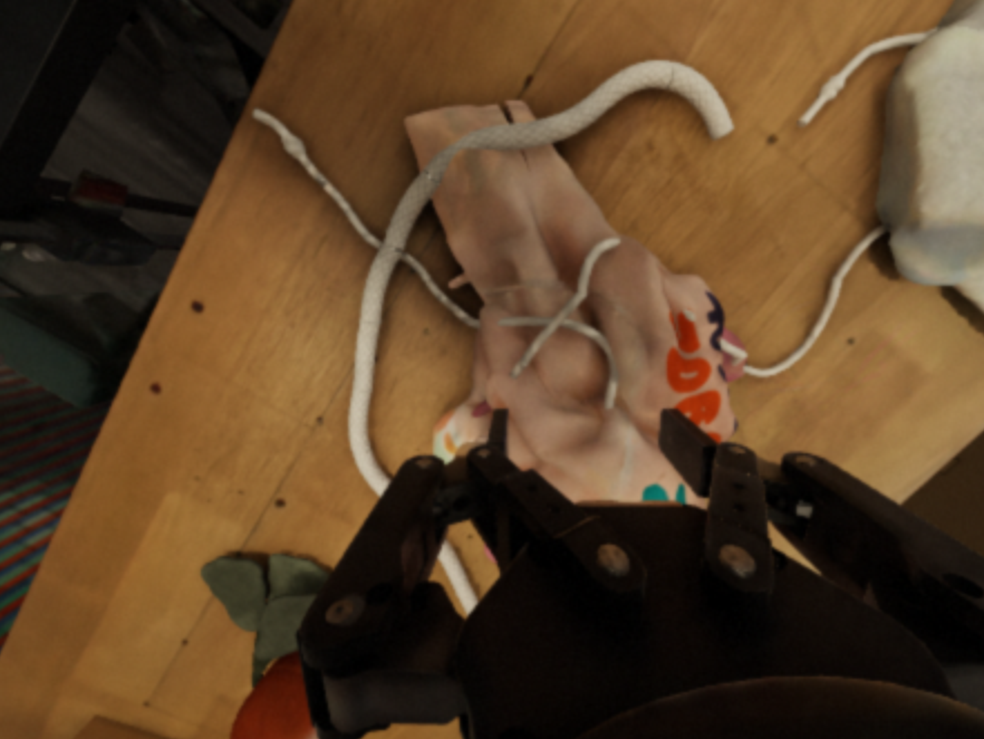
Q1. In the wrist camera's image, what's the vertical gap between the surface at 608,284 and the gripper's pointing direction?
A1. 6.5 cm up

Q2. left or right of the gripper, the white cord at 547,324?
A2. left

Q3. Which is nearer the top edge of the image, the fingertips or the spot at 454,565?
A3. the fingertips

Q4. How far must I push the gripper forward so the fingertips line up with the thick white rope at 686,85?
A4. 8.1 cm

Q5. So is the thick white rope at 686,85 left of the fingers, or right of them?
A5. right

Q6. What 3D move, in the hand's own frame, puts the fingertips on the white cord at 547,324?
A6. 1.5 cm left, then 4.2 cm up, then 3.7 cm forward

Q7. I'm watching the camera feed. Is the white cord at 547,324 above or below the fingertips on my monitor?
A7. above

